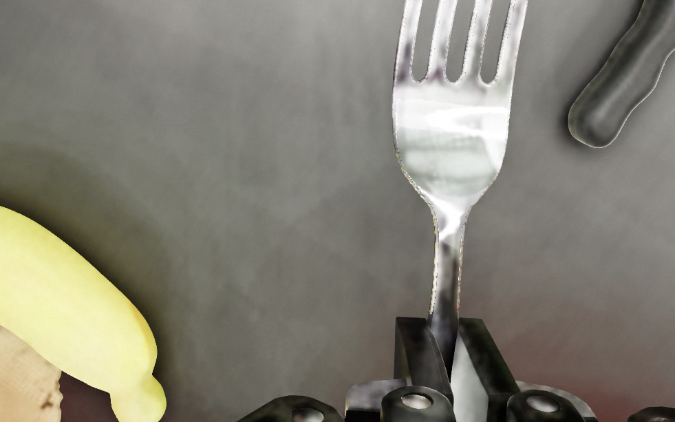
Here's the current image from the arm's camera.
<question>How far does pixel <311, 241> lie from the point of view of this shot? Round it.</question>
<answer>24 centimetres</answer>
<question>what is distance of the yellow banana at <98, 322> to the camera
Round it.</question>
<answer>21 centimetres</answer>
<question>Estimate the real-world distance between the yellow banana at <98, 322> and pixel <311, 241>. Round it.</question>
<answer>7 centimetres</answer>
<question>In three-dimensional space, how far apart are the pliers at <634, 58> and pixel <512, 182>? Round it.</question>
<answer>5 centimetres</answer>
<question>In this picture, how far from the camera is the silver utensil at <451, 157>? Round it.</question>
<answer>16 centimetres</answer>
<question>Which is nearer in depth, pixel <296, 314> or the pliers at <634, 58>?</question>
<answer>the pliers at <634, 58></answer>
